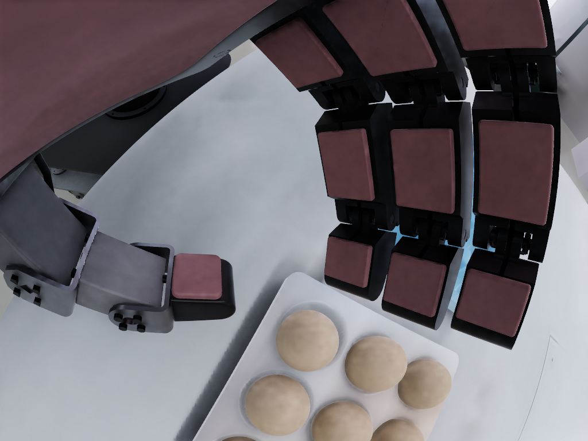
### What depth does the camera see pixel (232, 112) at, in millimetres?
260 millimetres

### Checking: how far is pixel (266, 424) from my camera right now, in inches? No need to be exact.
5 inches

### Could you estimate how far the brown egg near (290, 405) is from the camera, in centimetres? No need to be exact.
13 centimetres

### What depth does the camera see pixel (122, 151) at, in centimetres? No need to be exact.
56 centimetres

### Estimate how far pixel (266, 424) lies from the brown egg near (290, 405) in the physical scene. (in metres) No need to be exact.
0.02 metres

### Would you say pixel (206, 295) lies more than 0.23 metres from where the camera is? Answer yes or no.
no

